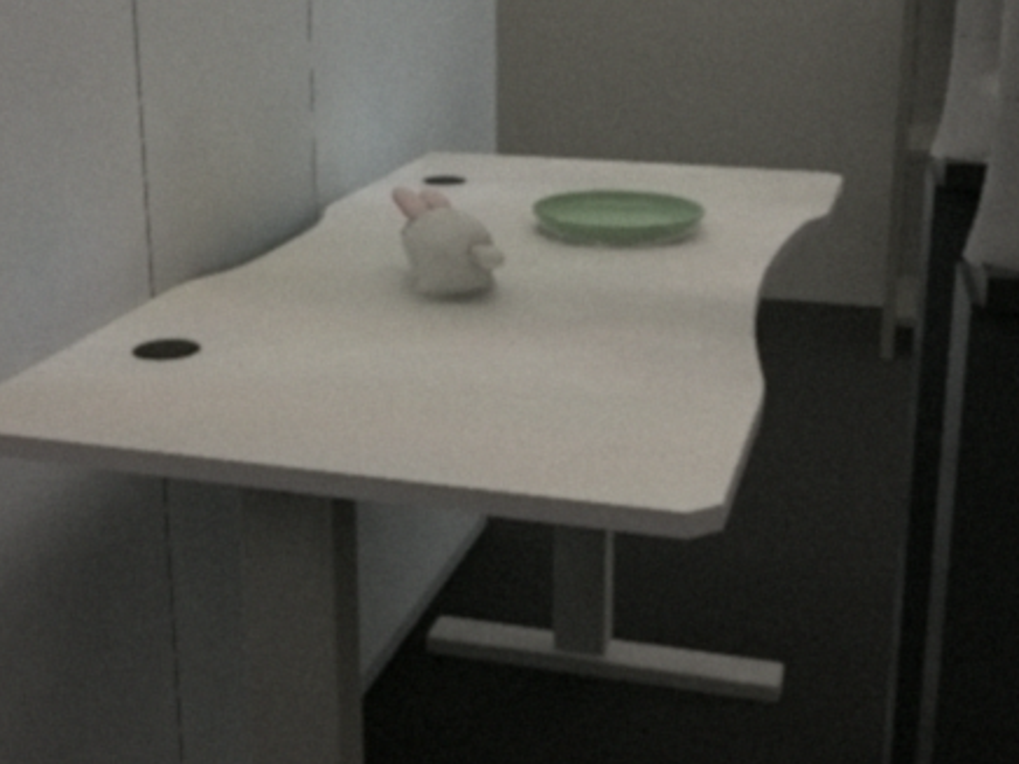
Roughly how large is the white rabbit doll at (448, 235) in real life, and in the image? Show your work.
Real span ~ 8.9 cm
Edges: (402, 245), (486, 228)
Span in pixels = sqrt((486 - 402)**2 + (245 - 228)**2) = 86 px
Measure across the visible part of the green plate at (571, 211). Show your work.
Real span ~ 19.1 cm
Edges: (535, 216), (702, 216)
Span in pixels = 702 - 535 = 167 px
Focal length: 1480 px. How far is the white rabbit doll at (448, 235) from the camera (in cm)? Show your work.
Depth = focal length * real span / span in pixels = 1480 * 8.9 / 86 = 153.2 cm
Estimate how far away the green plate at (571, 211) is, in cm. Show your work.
Depth = focal length * real span / span in pixels = 1480 * 19.1 / 167 = 169.3 cm
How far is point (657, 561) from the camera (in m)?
2.60
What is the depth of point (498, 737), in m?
2.07
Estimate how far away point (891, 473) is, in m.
2.99
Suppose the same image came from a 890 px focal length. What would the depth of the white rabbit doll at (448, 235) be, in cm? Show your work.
Depth = focal length * real span / span in pixels = 890 * 8.9 / 86 = 92.1 cm
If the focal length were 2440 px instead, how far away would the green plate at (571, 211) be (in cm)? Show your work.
Depth = focal length * real span / span in pixels = 2440 * 19.1 / 167 = 279.1 cm
